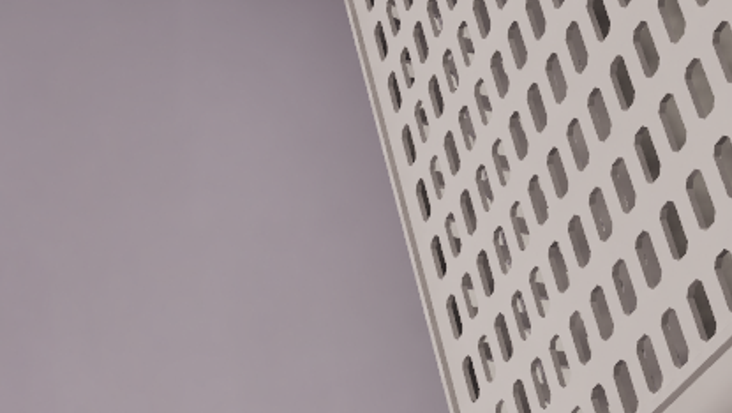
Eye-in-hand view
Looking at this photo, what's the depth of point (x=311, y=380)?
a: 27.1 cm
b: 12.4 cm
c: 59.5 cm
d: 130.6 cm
c
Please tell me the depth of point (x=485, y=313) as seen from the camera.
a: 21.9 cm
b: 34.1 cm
b
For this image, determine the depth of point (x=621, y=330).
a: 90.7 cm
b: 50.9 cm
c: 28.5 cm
c
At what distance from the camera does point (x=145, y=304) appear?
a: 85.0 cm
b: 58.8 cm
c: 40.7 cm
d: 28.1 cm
b
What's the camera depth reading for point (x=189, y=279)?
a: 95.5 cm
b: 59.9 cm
b
